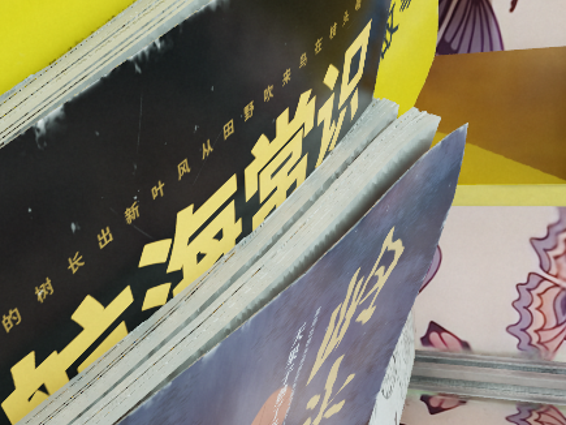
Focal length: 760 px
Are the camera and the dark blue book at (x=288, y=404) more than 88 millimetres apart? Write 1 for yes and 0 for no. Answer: 1
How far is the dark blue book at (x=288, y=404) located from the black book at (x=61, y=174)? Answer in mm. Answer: 98
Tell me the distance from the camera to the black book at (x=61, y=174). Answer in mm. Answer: 95
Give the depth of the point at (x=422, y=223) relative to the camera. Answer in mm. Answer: 197
